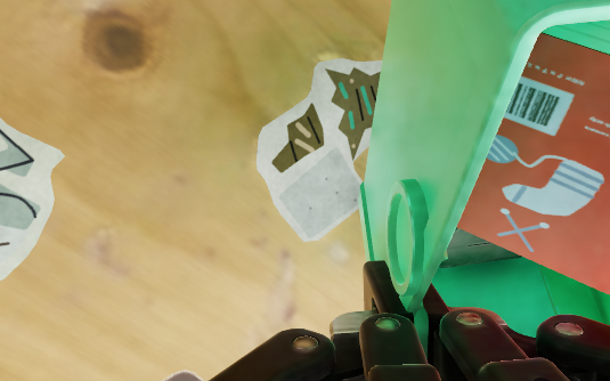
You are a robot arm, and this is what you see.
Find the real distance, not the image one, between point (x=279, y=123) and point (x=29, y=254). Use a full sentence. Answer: The segment joining point (x=279, y=123) and point (x=29, y=254) has a length of 4 inches.
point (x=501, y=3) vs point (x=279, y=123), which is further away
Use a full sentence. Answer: Checking point (x=501, y=3) against point (x=279, y=123), the farther from the camera turns out to be point (x=279, y=123).
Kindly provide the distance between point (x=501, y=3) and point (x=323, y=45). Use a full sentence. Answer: distance from point (x=501, y=3) to point (x=323, y=45) is roughly 6 inches
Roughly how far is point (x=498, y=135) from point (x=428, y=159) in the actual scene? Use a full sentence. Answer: The direct distance between point (x=498, y=135) and point (x=428, y=159) works out to 1 inch.
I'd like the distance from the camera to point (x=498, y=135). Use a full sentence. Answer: The camera is separated from point (x=498, y=135) by 5 inches.
